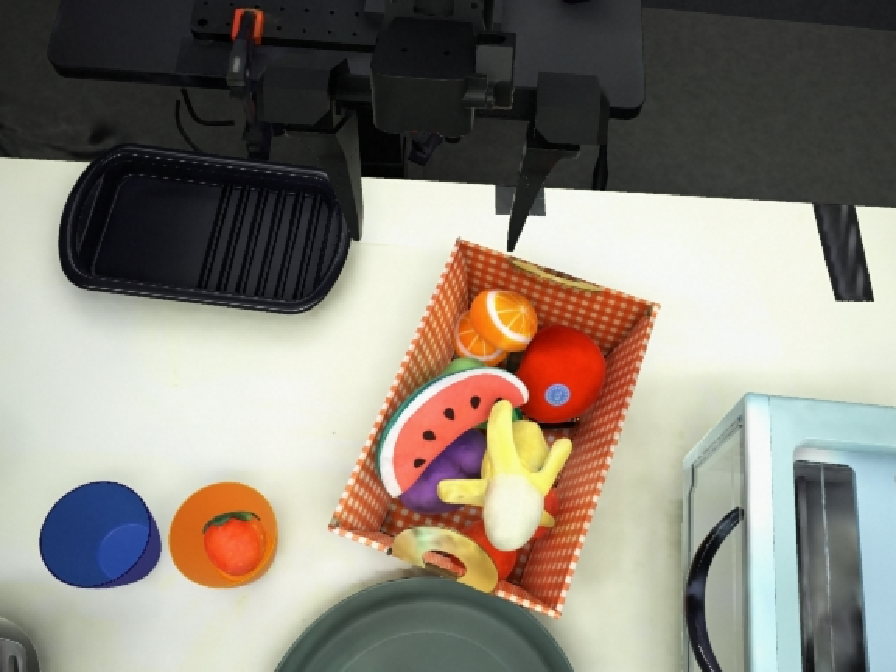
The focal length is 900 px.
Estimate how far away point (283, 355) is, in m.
0.81
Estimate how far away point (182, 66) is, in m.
0.90
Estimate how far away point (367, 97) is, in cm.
47.9
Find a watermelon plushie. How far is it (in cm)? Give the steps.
Pixel: (399, 469)
Edges: (376, 465), (506, 370)
Size in pixels = √((506 - 376)² + (465 - 370)²) = 161 px
Physical size ≈ 12.4 cm
Depth = focal length × physical size / size in pixels = 900 × 12.4 / 161 = 69.3 cm
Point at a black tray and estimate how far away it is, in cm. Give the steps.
Pixel: (185, 231)
Edges: (62, 210), (349, 246)
Size in pixels = √((349 - 62)² + (246 - 210)²) = 289 px
Physical size ≈ 25.9 cm
Depth = focal length × physical size / size in pixels = 900 × 25.9 / 289 = 80.7 cm
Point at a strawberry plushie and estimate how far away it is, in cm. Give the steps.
Pixel: (237, 531)
Edges: (231, 511), (239, 575)
Size in pixels = √((239 - 231)² + (575 - 511)²) = 64 px
Physical size ≈ 4.9 cm
Depth = focal length × physical size / size in pixels = 900 × 4.9 / 64 = 68.9 cm
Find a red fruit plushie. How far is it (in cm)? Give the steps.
Pixel: (573, 380)
Edges: (531, 340), (584, 411)
Size in pixels = √((584 - 531)² + (411 - 340)²) = 89 px
Physical size ≈ 7.5 cm
Depth = focal length × physical size / size in pixels = 900 × 7.5 / 89 = 75.8 cm
